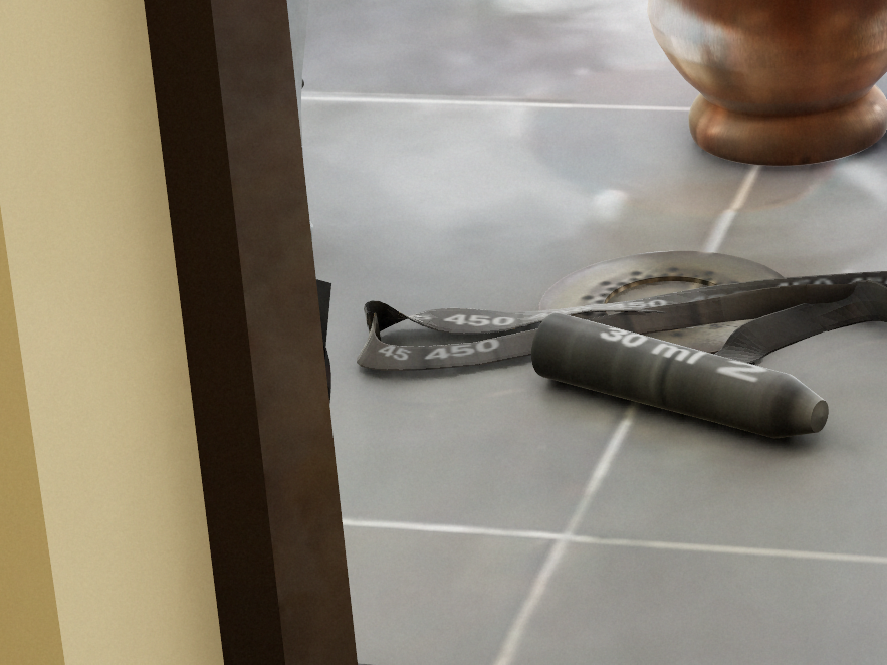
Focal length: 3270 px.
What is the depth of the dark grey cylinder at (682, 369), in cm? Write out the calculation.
Actual size: about 2.4 cm
Edges: (671, 410), (688, 347)
Size in pixels = sqrt((688 - 671)^2 + (410 - 347)^2) = 65 px
Depth = focal length * actual size / size in pixels = 3270 * 2.4 / 65 = 120.7 cm
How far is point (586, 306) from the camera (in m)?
1.282
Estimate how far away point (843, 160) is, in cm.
141.7
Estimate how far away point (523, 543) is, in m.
1.122
